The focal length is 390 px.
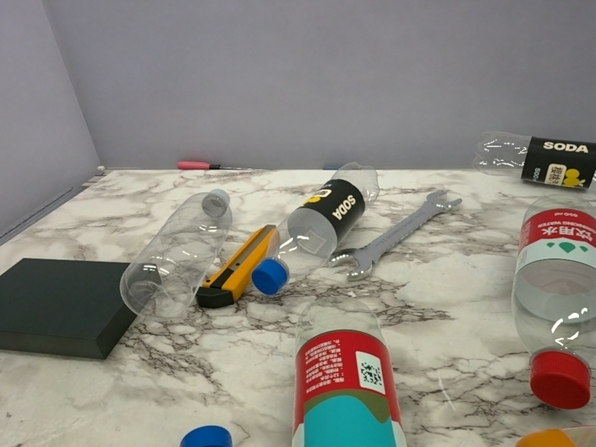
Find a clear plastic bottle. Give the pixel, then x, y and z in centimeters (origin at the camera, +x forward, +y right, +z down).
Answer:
(167, 263), at (32.5, -11.0, 3.4)

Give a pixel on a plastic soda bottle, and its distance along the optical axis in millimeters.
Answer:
(332, 213), 403 millimeters

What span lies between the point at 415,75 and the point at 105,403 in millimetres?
552

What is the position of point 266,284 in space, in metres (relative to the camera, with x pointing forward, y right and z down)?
(0.348, -0.029, 0.055)

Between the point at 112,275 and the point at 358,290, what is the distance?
24.4 centimetres

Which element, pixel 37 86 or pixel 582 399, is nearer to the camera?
pixel 582 399

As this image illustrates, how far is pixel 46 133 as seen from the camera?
0.64 metres

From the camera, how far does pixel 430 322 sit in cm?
33.2

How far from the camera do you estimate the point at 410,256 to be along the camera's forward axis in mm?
415

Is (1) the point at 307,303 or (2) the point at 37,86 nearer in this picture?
(1) the point at 307,303

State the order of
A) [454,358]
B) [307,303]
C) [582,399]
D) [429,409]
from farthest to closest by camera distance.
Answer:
[307,303], [454,358], [429,409], [582,399]

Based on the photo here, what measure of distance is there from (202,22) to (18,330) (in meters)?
0.49

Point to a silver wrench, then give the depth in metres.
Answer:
(366, 253), 0.410 metres

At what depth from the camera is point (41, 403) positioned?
0.29 meters

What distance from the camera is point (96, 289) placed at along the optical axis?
1.198 ft

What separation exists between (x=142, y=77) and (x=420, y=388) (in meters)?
0.63

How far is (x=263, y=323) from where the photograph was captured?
1.137 ft

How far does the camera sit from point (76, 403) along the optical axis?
0.955ft

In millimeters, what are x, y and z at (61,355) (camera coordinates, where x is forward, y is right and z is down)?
(333, -204, 114)

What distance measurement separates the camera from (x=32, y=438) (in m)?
0.27
